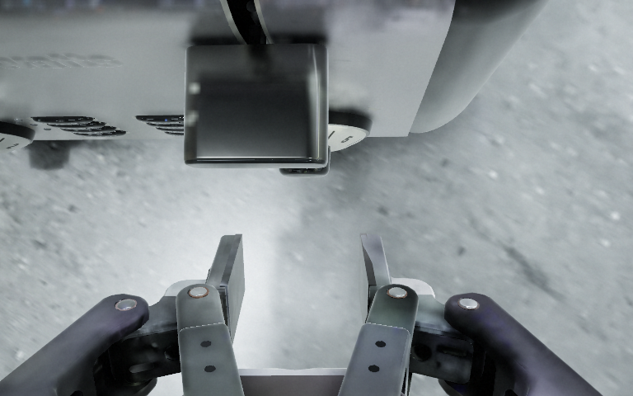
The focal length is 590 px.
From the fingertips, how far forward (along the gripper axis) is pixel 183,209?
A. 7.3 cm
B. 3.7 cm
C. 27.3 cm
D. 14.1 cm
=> A. 7.3 cm
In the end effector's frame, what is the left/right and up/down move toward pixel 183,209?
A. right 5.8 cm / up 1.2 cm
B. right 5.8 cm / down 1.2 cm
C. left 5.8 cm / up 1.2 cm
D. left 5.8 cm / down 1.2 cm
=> D. left 5.8 cm / down 1.2 cm
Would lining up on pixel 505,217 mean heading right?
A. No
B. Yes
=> B. Yes
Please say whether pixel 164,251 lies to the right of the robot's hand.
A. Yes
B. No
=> B. No
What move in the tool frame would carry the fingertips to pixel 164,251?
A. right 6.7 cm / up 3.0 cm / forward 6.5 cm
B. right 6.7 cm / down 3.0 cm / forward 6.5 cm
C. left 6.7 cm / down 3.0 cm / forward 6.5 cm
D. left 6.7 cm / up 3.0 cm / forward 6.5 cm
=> C. left 6.7 cm / down 3.0 cm / forward 6.5 cm
